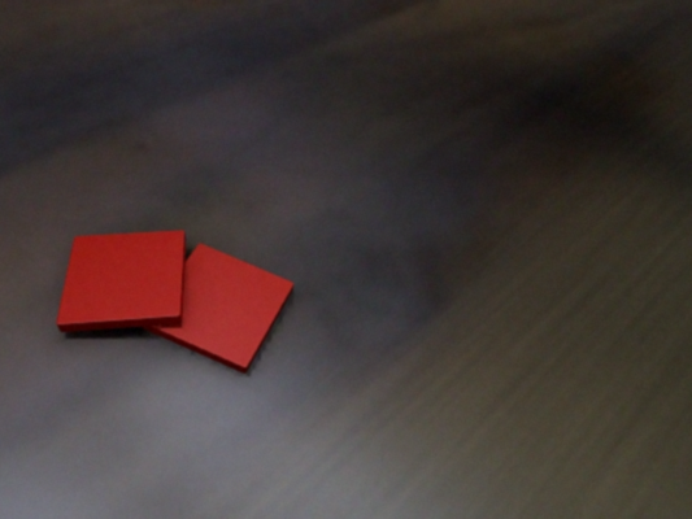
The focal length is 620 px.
How much distance lies between point (x=445, y=431) and point (x=33, y=400), point to point? Use cm. Answer in JSON.
Answer:
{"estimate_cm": 9}
how far point (x=671, y=400) from the red tile seen at (x=146, y=283)
Use cm. Answer in JSON.
Answer:
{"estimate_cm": 13}
Checking: how far is point (x=671, y=400) from my camera right now? Use cm. Answer in JSON.
Answer:
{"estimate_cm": 15}
Please report the distance between the lens and the red tile seen at (x=146, y=283). Use cm. Answer in JSON.
Answer:
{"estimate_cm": 14}
Which is farther from the spot the photo was taken from, point (x=445, y=431) or point (x=342, y=129)? Answer in JSON.
Answer:
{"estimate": "point (x=342, y=129)"}
Along the viewing direction, how far away is point (x=226, y=216)? Use cm. Answer in JSON.
Answer:
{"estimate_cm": 16}
